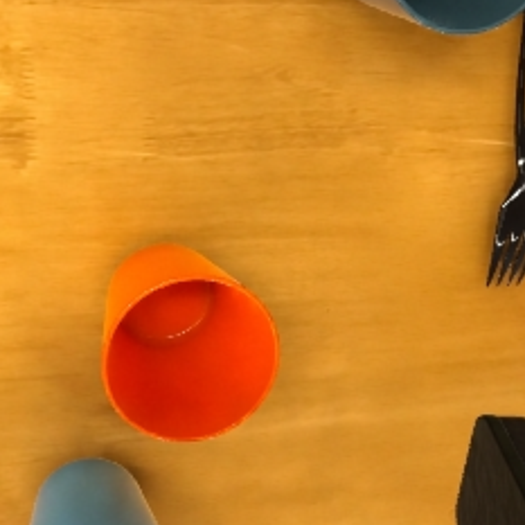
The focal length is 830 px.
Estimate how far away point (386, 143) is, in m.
0.428
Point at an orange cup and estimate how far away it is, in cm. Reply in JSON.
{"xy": [185, 330], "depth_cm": 43.2}
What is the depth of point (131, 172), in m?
0.408
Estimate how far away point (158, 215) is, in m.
0.416
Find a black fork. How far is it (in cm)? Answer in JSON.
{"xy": [519, 219], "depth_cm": 43.5}
